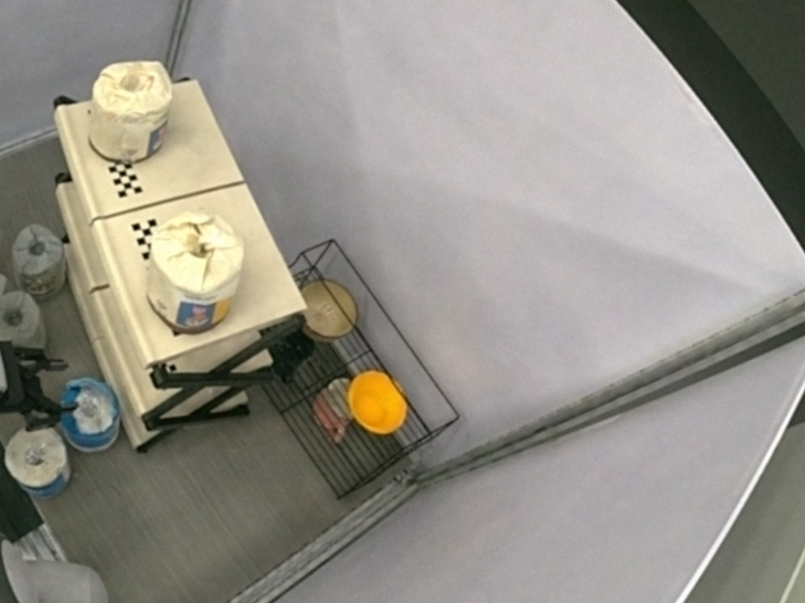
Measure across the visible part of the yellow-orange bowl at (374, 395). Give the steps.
Physical size ≈ 12.2 cm
Opposite edges: (356, 377), (394, 429)
Apparent size = sqrt((394 - 356)^2 + (429 - 377)^2) = 64 px
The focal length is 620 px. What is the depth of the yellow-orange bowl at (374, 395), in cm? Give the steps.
Depth = focal length * physical size / apparent size = 620 * 12.2 / 64 = 118.2 cm
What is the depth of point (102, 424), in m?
0.965
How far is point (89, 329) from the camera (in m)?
1.098
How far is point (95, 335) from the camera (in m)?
1.097
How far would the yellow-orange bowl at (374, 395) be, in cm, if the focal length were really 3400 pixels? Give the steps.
Depth = focal length * physical size / apparent size = 3400 * 12.2 / 64 = 648.1 cm
